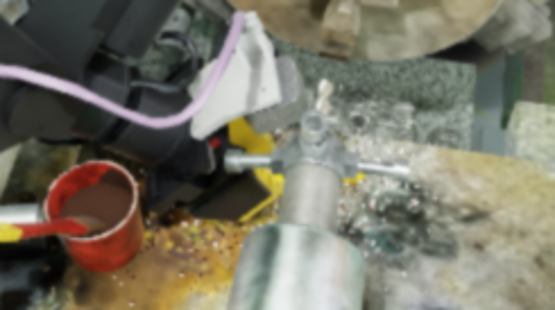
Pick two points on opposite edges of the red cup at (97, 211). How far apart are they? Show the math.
Real size: about 8.0 cm
Endpoints: (70, 168), (130, 262)
Size in the image = sqrt((130 - 70)^2 + (262 - 168)^2) = 112 px
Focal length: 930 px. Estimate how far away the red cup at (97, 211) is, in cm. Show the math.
Depth = focal length * real size / size in the image = 930 * 8.0 / 112 = 66.4 cm
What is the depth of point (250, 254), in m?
0.51
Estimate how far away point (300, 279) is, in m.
0.50
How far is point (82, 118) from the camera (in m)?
0.58
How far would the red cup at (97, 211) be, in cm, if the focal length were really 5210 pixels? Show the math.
Depth = focal length * real size / size in the image = 5210 * 8.0 / 112 = 372.1 cm
